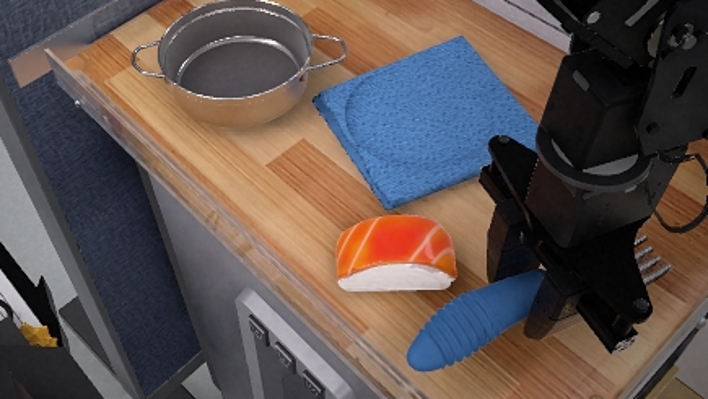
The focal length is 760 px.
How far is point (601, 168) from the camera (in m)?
0.275
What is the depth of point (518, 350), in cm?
37.4
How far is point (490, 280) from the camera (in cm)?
36.9
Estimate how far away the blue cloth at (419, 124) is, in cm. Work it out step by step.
True span ≈ 11.5 cm
Opposite edges: (346, 154), (508, 89)
Apparent span = √((508 − 346)² + (154 − 89)²) = 175 px
Distance from the camera = focal length × true span ÷ apparent span = 760 × 11.5 ÷ 175 = 49.9 cm
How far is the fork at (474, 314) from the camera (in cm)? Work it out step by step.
True span ≈ 2.5 cm
Opposite edges: (460, 294), (492, 340)
Apparent span = √((492 − 460)² + (340 − 294)²) = 56 px
Distance from the camera = focal length × true span ÷ apparent span = 760 × 2.5 ÷ 56 = 33.9 cm
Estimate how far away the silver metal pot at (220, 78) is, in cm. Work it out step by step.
True span ≈ 10.2 cm
Opposite edges: (181, 108), (288, 8)
Apparent span = √((288 − 181)² + (108 − 8)²) = 146 px
Distance from the camera = focal length × true span ÷ apparent span = 760 × 10.2 ÷ 146 = 53.1 cm
